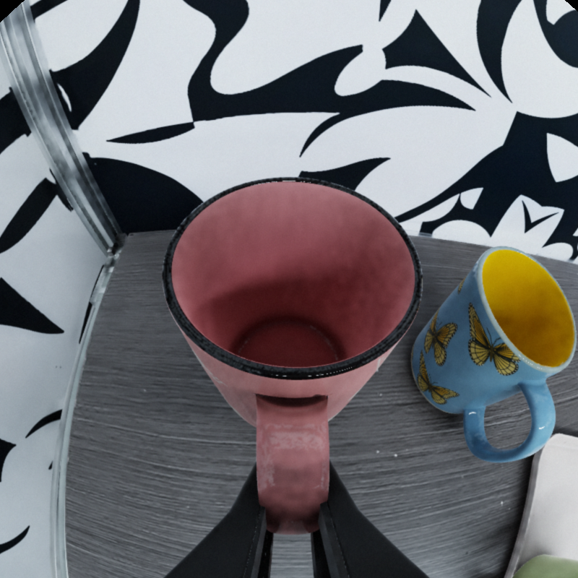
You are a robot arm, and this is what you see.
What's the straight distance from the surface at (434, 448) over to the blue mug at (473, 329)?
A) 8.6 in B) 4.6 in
B)

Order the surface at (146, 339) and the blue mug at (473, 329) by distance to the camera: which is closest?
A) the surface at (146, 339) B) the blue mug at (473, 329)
B)

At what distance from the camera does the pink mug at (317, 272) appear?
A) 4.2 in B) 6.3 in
B)

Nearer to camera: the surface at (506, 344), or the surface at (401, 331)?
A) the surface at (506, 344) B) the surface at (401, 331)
B)

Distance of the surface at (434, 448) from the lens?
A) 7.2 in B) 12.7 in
A)

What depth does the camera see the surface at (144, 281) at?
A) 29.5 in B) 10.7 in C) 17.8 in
B)

